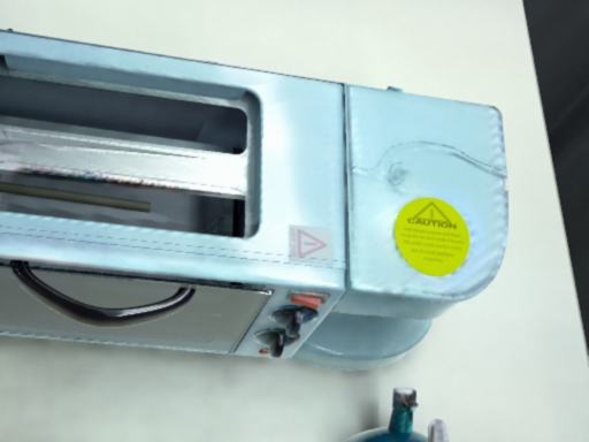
Pixel <275, 261> lies at roughly 758 mm from the camera.
From where the picture was taken, the light blue toaster oven at <329, 256> is about 769 mm away.
In camera coordinates, pixel <402, 349> has a depth of 938 mm.
The distance between the lens and pixel <345, 329> is 931 mm.
